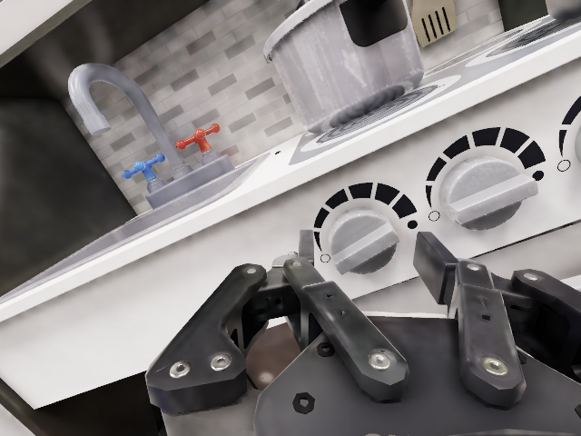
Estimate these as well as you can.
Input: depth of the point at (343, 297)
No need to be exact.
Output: 9 cm
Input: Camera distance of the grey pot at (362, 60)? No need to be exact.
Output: 21 cm
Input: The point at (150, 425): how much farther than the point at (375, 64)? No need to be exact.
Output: 15 cm
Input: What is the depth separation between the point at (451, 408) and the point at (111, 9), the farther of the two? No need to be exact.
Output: 23 cm
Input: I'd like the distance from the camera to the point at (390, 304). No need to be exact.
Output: 20 cm
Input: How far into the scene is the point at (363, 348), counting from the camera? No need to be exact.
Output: 7 cm
